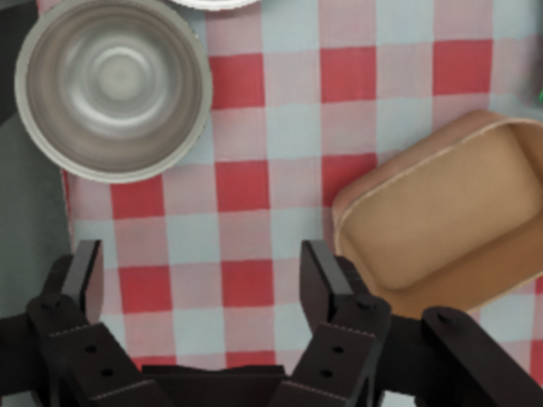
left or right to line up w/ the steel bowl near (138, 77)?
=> left
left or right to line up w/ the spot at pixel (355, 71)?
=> right
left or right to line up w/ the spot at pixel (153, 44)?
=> left
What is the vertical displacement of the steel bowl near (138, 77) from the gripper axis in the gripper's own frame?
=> up: 1.1 cm
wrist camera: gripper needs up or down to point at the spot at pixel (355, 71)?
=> up
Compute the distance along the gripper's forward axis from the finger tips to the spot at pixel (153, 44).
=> 28.0 cm
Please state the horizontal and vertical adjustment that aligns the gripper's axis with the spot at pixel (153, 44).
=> left: 2.5 cm / up: 3.5 cm
